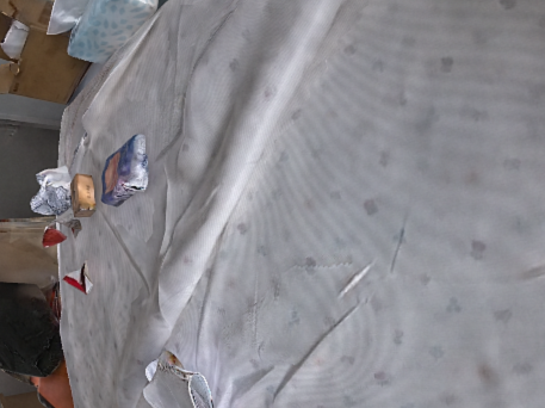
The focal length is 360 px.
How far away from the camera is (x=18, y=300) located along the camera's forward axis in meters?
0.662

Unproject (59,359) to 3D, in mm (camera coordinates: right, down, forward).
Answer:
(-483, 333, 650)

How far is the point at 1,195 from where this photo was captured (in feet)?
4.663

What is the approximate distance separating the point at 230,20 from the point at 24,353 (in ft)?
2.675

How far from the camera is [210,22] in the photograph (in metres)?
0.253

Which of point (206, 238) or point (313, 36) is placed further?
point (206, 238)

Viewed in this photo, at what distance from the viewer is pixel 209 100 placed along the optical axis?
23.1cm

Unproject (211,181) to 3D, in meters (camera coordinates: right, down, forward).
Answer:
(-0.040, -0.015, 0.232)

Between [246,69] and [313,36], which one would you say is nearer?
[313,36]

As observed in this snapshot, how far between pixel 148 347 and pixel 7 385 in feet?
5.486

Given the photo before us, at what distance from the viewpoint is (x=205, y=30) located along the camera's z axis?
25.5 centimetres

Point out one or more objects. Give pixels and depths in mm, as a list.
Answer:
- folded grey sheet [178, 400]: 220 mm

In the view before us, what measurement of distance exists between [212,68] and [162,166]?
0.099 m

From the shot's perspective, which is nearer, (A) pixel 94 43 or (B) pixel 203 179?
(B) pixel 203 179

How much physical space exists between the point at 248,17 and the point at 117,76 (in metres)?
0.224

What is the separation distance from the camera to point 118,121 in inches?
14.07

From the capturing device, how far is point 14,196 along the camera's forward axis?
1475 millimetres

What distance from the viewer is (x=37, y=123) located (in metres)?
1.565
